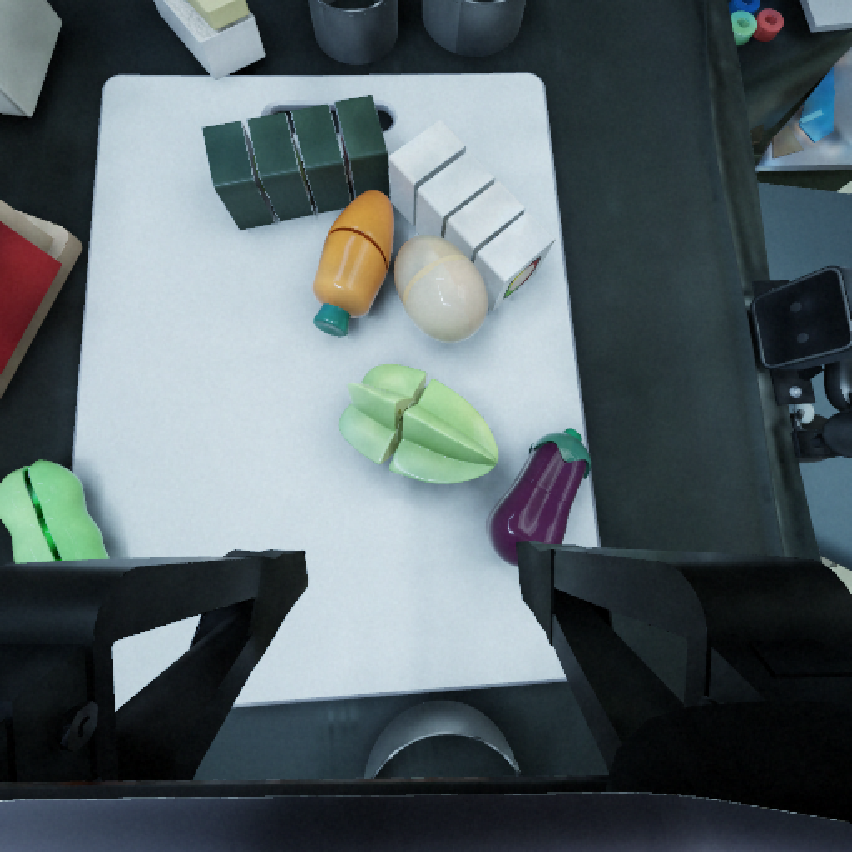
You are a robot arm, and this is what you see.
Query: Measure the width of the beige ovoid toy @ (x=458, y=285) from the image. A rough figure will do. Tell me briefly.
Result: About 4 centimeters across.
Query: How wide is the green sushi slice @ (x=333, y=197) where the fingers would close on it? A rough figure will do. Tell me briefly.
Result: About 2 centimeters across.
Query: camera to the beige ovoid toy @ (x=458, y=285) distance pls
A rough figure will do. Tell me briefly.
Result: About 21 centimeters.
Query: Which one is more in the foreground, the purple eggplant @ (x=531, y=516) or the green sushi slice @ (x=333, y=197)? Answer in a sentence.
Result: The purple eggplant is the nearer one.
